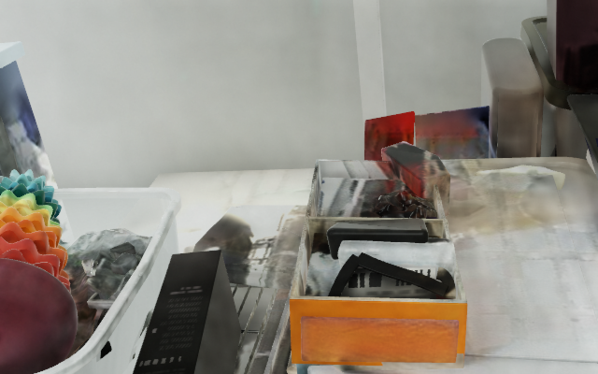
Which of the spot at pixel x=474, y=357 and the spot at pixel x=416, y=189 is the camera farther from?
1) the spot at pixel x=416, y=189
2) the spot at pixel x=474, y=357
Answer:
1
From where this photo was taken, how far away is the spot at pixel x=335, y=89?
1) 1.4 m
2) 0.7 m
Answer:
1
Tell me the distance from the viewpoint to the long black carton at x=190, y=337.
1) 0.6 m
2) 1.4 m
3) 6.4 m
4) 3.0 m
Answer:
1
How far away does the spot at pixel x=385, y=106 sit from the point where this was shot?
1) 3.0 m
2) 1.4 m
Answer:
2
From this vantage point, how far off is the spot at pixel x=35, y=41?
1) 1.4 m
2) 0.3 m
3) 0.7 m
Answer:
1
